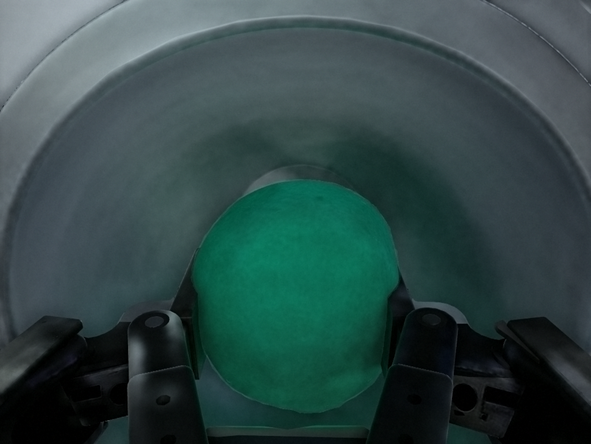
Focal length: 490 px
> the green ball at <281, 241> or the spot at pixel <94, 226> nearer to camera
the green ball at <281, 241>
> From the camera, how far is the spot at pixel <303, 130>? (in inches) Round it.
~6 in
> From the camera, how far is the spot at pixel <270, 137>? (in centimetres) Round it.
~16 cm
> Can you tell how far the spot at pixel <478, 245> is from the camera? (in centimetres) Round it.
~16 cm
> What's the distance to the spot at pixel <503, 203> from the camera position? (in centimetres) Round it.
~14 cm
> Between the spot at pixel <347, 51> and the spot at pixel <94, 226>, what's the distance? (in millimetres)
~87 mm
